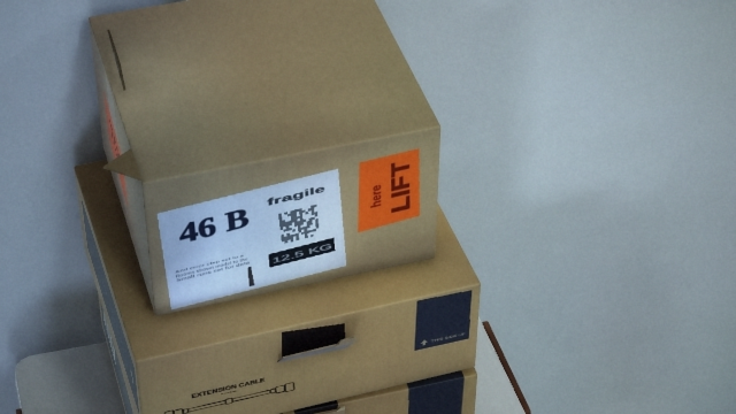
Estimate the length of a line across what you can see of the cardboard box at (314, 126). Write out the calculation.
Physical size ≈ 27.9 cm
Opposite edges: (106, 169), (428, 103)
Size in pixels = √((428 - 106)² + (169 - 103)²) = 329 px
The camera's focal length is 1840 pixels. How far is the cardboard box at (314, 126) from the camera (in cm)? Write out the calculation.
Distance from the camera = focal length · physical size / size in pixels = 1840 · 27.9 / 329 = 156.0 cm
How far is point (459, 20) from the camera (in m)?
1.805
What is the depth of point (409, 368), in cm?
167.5
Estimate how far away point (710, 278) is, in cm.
212.9
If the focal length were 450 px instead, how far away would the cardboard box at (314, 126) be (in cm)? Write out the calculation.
Distance from the camera = focal length · physical size / size in pixels = 450 · 27.9 / 329 = 38.2 cm
